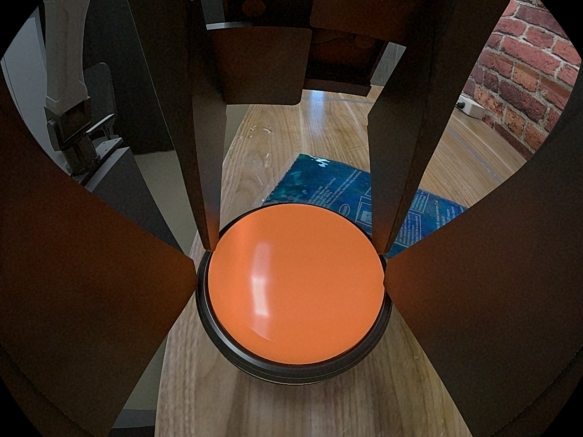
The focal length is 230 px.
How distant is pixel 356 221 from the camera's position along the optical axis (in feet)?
0.672

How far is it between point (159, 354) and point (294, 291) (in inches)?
45.26

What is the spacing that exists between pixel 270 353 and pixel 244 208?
7.18 inches

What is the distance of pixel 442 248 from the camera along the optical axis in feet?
0.158

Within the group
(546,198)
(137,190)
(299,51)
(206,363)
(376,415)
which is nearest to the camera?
(546,198)

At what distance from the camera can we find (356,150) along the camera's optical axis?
31.7 cm

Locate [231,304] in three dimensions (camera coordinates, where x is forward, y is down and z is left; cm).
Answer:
(7.4, 3.0, 2.1)

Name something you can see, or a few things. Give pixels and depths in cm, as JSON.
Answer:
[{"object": "white power outlet box", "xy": [470, 104], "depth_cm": 49.8}, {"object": "orange button", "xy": [329, 313], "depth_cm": 7.3}]

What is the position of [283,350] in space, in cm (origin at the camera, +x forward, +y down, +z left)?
(6.5, 4.2, 0.2)

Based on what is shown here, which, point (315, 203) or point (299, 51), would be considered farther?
point (315, 203)

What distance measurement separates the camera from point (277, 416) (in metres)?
0.107

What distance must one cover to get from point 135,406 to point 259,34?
4.243 feet

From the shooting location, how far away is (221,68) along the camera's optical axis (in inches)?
3.37

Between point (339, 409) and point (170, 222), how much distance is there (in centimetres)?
154.3

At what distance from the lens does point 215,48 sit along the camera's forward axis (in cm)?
7.4

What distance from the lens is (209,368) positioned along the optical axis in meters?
0.128

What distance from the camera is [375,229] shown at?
0.319 ft

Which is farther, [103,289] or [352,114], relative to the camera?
[352,114]
